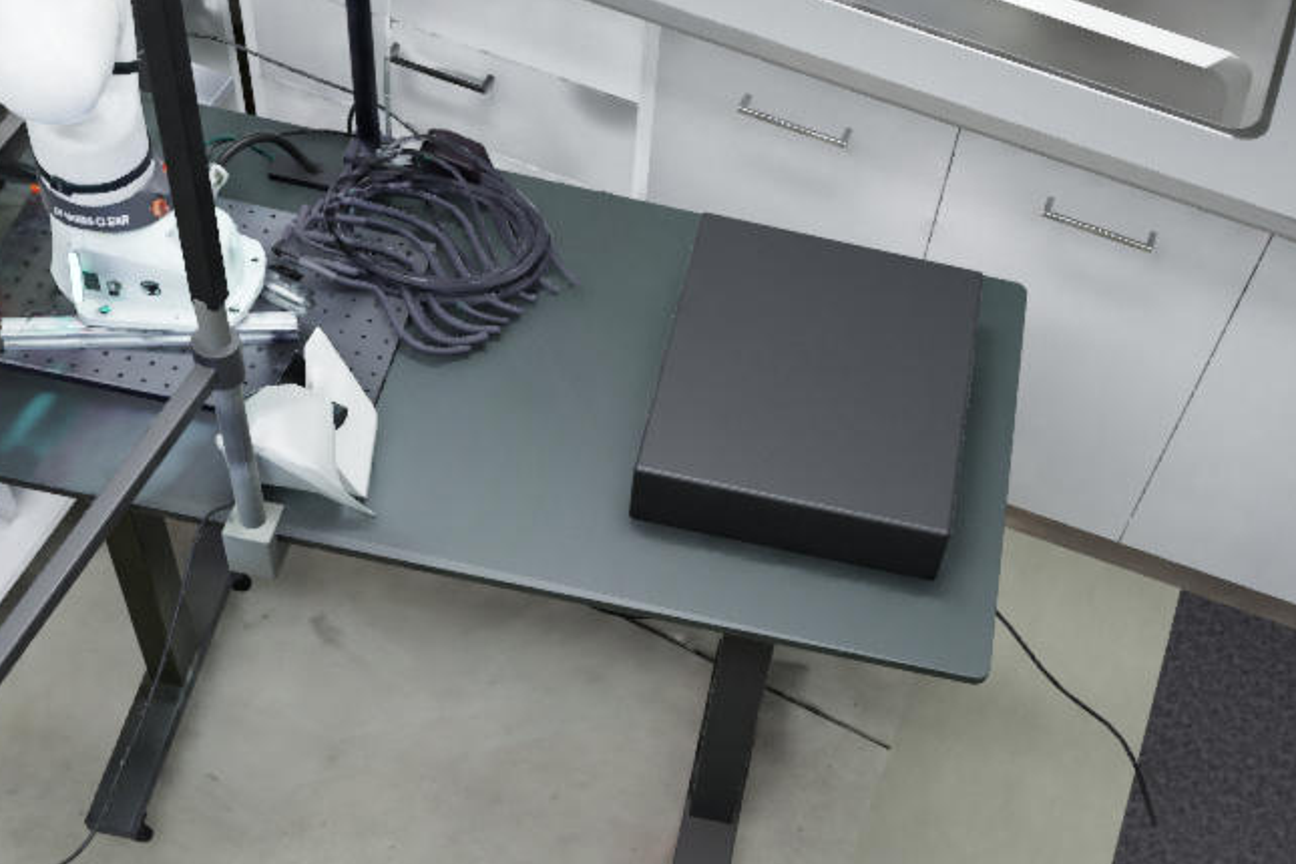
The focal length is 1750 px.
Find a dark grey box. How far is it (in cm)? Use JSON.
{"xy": [860, 406], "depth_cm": 191.5}
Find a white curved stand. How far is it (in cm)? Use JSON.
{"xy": [310, 455], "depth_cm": 177.1}
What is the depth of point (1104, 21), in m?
2.82
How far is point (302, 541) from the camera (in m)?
1.82
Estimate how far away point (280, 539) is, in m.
1.83
